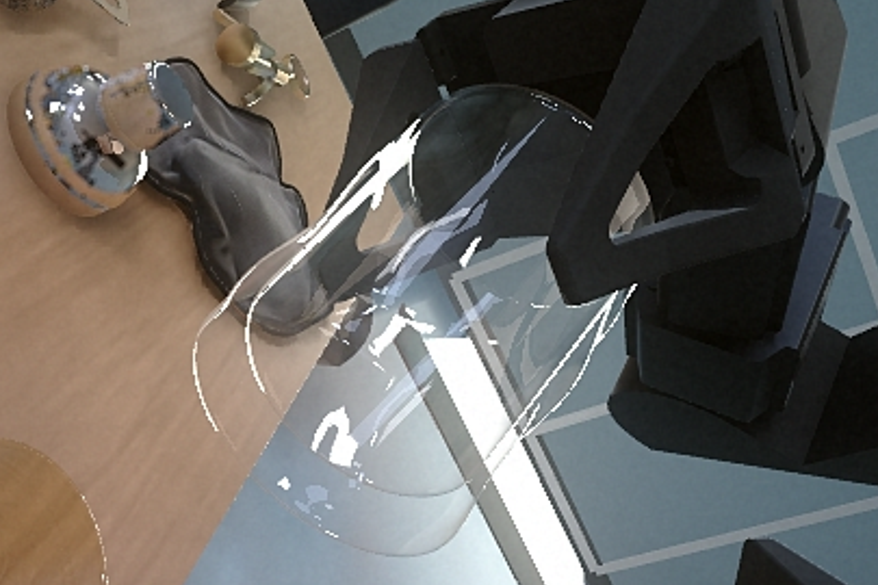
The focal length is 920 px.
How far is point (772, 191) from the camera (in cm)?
21.2
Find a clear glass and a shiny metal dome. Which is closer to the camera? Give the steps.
Clear glass: pixel (447, 336), depth ≈ 16.0 cm
Shiny metal dome: pixel (76, 115), depth ≈ 49.2 cm
Depths: 16.0 < 49.2
Answer: clear glass
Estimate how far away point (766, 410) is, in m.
0.506
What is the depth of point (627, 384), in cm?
54.1
